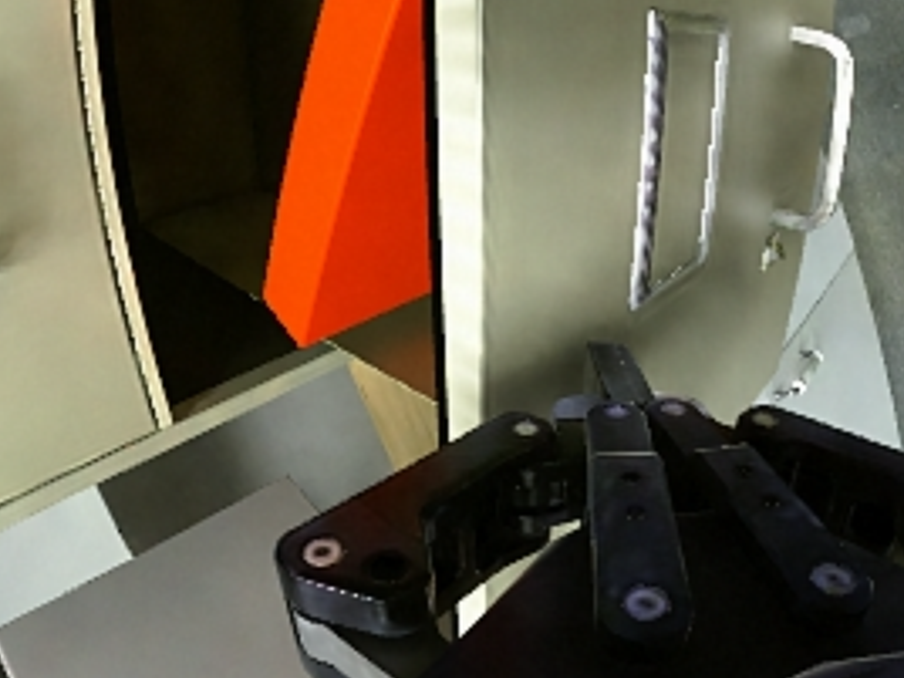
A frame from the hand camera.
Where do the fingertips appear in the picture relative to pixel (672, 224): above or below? below
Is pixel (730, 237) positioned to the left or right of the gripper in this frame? right
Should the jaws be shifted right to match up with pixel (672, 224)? yes
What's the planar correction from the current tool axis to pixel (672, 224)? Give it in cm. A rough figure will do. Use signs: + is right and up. 3, 4
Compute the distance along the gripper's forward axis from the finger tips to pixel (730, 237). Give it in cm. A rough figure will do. 8
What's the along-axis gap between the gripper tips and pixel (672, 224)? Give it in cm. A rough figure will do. 3
